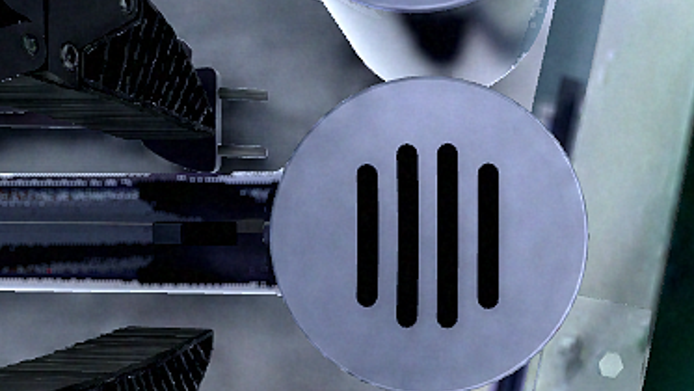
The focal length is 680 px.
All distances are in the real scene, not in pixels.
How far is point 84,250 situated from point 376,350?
0.086 metres

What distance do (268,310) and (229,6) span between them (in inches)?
4.25

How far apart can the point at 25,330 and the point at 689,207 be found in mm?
251

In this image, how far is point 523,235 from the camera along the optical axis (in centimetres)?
14.6

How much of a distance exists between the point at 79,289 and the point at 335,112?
3.80 inches

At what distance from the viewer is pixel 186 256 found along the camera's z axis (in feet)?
0.597

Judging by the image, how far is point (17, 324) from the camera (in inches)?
9.55

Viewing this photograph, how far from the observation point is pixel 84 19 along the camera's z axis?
138 mm

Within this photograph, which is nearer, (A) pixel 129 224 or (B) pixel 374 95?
(B) pixel 374 95

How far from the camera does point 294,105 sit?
0.821 feet

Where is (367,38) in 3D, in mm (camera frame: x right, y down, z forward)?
(6, -41, 180)

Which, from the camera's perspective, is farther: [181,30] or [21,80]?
[181,30]

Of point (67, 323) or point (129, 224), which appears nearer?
point (129, 224)

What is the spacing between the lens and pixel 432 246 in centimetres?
15.3

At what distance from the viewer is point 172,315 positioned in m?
0.245

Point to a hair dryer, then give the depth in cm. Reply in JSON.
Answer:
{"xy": [387, 261], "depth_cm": 15.4}

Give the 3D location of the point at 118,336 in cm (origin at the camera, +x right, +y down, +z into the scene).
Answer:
(-5.9, 3.7, 18.4)

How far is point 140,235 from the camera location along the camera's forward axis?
0.184 meters
